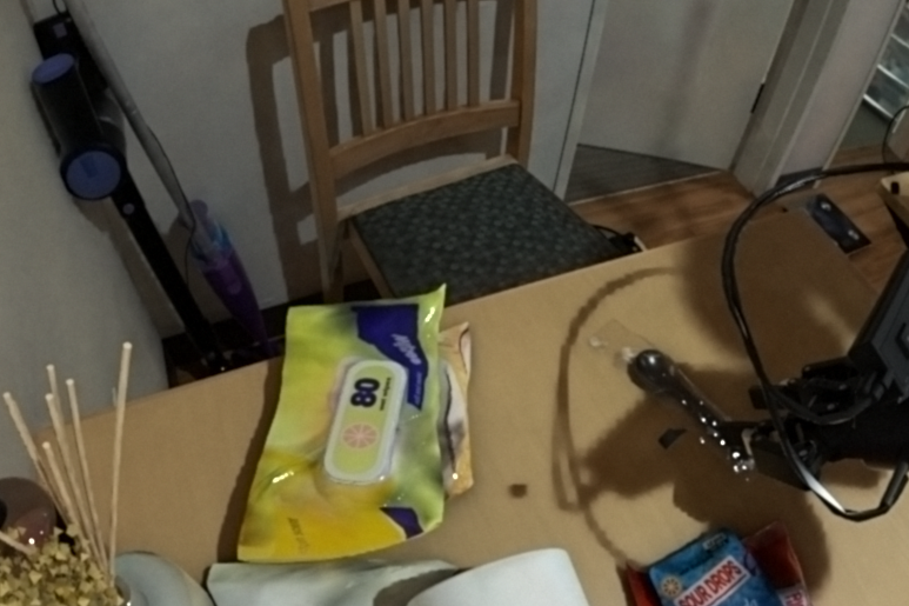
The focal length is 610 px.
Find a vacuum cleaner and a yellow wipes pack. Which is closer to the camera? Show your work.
Vacuum cleaner: at (77, 126), depth: about 71.8 cm
Yellow wipes pack: at (339, 419), depth: about 41.9 cm
Depths: 41.9 < 71.8
Answer: yellow wipes pack
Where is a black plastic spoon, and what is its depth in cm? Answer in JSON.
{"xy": [623, 345], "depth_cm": 52.2}
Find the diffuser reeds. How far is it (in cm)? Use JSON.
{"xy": [62, 441], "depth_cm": 21.0}
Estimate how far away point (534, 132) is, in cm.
130.1
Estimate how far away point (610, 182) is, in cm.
190.1
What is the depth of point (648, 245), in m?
1.729
